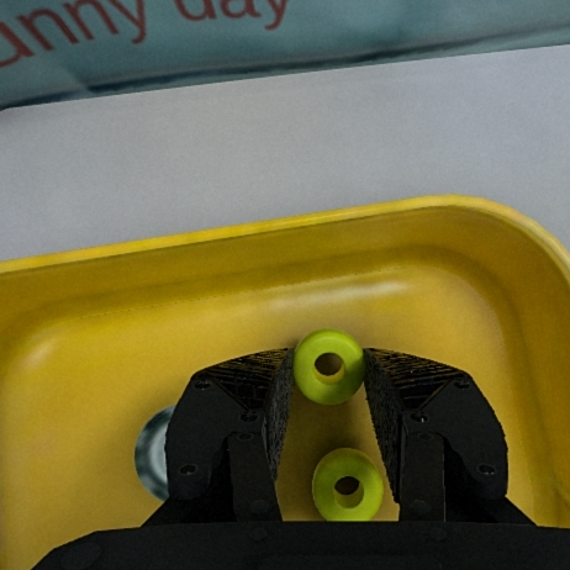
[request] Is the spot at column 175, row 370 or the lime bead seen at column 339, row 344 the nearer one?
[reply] the lime bead seen at column 339, row 344
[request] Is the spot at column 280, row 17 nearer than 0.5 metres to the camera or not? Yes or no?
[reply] yes
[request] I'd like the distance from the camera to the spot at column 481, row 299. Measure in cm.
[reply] 21.8 centimetres
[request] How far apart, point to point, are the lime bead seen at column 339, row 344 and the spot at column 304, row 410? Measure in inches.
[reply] 1.9 inches
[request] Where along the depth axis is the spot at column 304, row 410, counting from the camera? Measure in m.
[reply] 0.216 metres
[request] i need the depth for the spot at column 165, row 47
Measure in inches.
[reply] 9.3 inches
